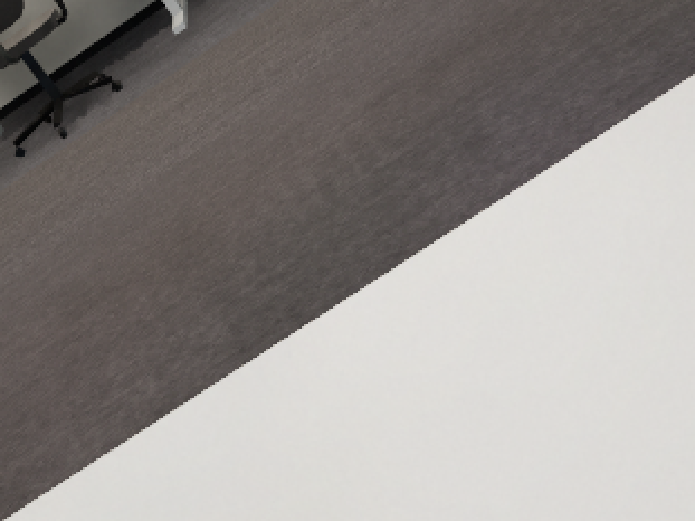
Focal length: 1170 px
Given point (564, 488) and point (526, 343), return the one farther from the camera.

Looks like point (526, 343).

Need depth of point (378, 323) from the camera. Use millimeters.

It's about 567mm away.

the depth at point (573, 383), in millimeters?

Estimated at 449mm.

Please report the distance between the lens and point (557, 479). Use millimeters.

412mm from the camera.

